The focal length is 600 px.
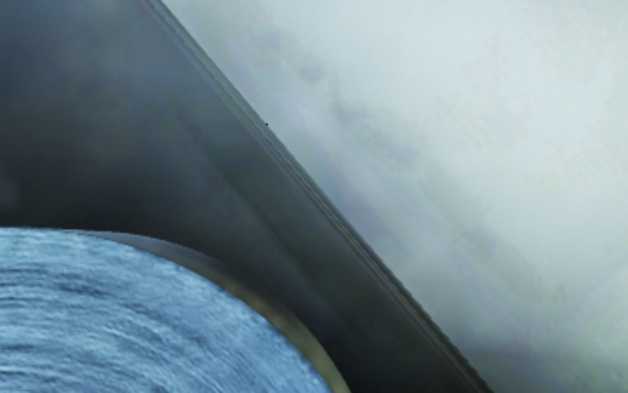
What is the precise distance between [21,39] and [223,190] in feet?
0.259

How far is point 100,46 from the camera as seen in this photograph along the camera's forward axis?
18.9 centimetres

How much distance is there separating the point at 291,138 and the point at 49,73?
7.8cm

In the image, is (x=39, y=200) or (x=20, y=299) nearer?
(x=20, y=299)

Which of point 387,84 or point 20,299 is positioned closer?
point 20,299

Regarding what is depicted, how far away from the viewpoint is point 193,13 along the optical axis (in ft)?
0.632

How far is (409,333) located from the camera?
0.194 m

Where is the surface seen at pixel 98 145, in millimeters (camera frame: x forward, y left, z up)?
(188, 67, 16)

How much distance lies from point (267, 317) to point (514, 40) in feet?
0.451

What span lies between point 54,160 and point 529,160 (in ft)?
0.500

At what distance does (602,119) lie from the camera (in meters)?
0.204

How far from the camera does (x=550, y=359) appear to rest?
0.648 feet

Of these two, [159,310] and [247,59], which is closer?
[159,310]

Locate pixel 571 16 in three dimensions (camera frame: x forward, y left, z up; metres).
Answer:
(0.205, -0.090, 0.063)

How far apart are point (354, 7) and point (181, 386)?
0.134 meters

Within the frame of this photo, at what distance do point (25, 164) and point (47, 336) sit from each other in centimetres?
8.8

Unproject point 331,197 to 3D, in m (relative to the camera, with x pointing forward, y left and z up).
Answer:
(0.194, -0.006, 0.000)

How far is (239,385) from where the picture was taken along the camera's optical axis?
0.379ft

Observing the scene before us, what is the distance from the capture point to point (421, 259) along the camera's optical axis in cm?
19.5

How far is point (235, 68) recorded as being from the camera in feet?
0.633

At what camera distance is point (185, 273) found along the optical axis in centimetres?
11.7
